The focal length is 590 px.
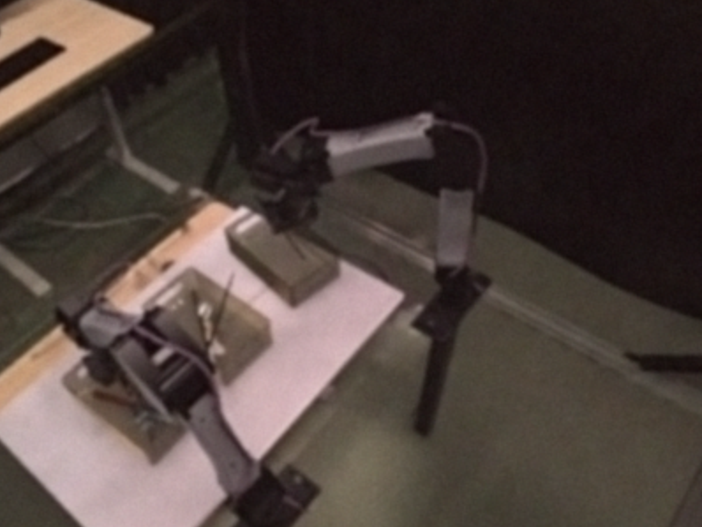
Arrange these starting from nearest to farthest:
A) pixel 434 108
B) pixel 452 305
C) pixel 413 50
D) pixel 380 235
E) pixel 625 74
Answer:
pixel 434 108 < pixel 452 305 < pixel 625 74 < pixel 413 50 < pixel 380 235

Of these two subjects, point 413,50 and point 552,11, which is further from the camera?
point 413,50

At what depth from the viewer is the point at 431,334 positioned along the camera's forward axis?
4.167ft

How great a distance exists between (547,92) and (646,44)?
31.9 cm

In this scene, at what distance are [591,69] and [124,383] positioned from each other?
1531 mm

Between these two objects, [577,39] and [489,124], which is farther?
[489,124]

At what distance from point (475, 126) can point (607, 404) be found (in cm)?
101.3

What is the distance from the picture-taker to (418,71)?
7.039ft

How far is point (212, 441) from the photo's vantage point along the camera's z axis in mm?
809

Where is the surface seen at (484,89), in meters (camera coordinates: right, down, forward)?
(0.419, -0.561, 2.065)

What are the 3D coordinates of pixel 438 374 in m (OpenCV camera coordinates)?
(0.215, 0.285, 1.507)

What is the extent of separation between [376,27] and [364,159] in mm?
1293

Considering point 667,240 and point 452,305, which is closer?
point 452,305

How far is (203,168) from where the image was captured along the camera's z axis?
2602 mm

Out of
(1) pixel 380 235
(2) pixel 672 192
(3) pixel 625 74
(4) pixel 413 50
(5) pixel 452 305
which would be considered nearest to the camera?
(5) pixel 452 305

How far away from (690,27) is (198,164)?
180.6cm

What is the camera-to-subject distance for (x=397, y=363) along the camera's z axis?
1.940 m

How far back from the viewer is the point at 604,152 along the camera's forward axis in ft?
6.371

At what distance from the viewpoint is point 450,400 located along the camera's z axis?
6.082 feet

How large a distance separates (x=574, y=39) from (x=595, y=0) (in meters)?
0.114

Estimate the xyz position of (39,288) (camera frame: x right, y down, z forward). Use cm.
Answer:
(-120.3, 9.2, 211.8)

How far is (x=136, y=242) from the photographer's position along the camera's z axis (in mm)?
2310

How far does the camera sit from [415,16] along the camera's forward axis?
80.27 inches
